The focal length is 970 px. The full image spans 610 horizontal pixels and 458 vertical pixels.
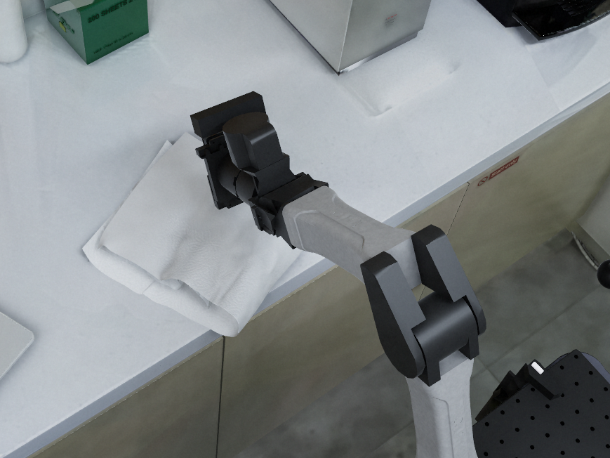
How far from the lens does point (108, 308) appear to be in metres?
1.283

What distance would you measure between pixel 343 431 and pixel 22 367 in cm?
102.7

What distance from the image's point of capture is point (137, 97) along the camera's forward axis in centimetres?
146.4

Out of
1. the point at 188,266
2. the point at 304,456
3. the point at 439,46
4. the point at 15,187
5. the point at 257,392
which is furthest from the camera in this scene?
the point at 304,456

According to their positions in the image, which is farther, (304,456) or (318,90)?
(304,456)

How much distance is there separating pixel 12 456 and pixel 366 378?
1.116 metres

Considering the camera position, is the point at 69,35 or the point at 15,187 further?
the point at 69,35

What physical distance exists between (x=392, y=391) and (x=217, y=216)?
38.39 inches

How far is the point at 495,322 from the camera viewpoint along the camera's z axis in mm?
2292

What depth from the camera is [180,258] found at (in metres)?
1.301

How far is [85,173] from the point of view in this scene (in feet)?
4.549

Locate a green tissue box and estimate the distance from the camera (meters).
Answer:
(109, 18), 1.441 meters

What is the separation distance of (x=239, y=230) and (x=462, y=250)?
647 millimetres

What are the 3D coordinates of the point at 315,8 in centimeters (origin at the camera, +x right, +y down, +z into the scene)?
(1.6, -33.5, 146.6)

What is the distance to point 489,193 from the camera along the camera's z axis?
1.667m

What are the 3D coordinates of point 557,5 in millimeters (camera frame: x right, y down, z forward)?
(420, -371, 1592)

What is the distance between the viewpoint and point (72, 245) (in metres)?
1.326

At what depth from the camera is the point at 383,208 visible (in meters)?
1.404
